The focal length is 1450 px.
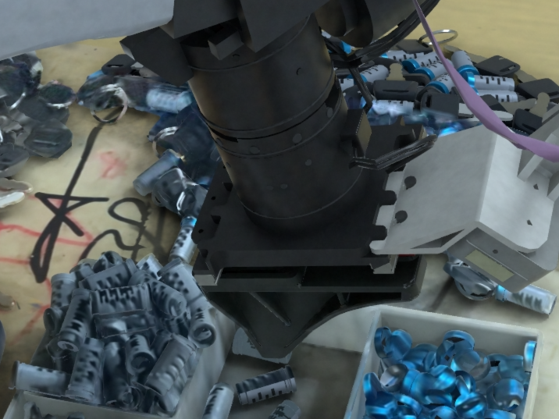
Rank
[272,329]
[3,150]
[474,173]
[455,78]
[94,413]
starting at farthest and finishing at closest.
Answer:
[3,150], [94,413], [272,329], [474,173], [455,78]

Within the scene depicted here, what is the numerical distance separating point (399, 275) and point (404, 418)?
0.137m

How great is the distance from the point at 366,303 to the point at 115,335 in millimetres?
168

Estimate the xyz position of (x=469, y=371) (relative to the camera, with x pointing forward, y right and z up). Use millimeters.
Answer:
(748, 98, -84)

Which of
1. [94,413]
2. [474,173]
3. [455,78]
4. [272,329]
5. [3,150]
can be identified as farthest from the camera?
[3,150]

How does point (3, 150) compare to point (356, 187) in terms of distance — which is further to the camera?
point (3, 150)

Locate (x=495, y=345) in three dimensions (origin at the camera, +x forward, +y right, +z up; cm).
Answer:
(74.6, 11.1, -7.0)

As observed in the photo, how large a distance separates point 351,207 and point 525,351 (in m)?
0.164

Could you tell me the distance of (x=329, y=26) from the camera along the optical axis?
0.590m

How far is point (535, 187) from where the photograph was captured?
594 mm

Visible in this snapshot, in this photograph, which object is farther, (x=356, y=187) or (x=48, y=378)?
(x=48, y=378)

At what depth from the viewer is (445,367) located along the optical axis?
2.434ft

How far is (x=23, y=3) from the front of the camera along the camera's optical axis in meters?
0.458

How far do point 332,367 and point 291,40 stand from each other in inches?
10.75

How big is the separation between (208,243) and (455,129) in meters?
0.259

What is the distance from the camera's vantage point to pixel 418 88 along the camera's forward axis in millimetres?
880

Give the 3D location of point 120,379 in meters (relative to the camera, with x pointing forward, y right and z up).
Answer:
(0.727, -0.079, -0.085)

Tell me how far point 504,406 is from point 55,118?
0.362 metres

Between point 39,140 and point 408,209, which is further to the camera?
point 39,140

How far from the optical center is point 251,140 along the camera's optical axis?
57.3 cm

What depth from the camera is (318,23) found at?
1.962ft

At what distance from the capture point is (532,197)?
58.8 cm

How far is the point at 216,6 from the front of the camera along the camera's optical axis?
0.503 metres
